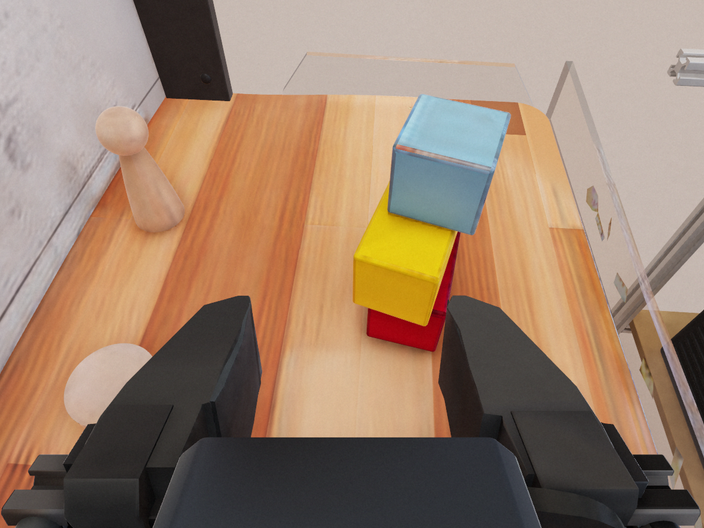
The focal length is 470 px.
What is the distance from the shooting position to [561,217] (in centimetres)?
24.0

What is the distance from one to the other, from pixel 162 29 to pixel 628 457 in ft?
0.962

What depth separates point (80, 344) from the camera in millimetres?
194

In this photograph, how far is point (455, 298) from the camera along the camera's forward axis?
4.19 inches

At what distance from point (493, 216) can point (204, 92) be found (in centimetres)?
19.3

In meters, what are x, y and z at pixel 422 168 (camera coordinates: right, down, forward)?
(0.021, -0.028, 0.139)

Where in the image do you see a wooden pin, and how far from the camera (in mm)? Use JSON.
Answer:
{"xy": [156, 205], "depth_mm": 221}

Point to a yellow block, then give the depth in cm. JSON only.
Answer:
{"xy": [389, 274], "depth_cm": 14.9}

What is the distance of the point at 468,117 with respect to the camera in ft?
0.477

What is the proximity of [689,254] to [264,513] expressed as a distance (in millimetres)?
613

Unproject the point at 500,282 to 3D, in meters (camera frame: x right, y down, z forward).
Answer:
(0.068, 0.008, 0.215)

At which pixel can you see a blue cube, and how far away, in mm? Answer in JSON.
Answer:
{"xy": [459, 163], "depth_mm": 133}

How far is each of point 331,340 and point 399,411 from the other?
1.57 inches

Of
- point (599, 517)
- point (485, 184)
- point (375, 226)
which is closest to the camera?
point (599, 517)

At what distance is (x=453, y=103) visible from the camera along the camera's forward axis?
0.492 ft

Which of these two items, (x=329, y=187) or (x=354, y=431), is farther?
(x=329, y=187)

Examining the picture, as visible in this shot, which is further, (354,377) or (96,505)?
(354,377)

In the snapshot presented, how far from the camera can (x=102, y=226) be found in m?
0.234

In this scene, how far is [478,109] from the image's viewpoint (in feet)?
0.486

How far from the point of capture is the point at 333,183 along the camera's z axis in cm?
25.4
